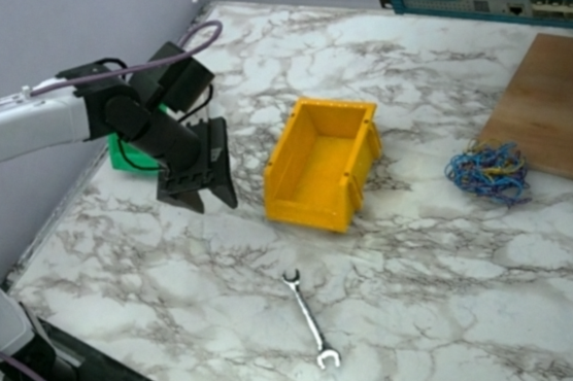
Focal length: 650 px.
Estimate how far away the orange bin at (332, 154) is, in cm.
93.9
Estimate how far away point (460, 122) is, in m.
0.92
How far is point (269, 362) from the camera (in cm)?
81.8
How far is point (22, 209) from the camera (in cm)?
115.4
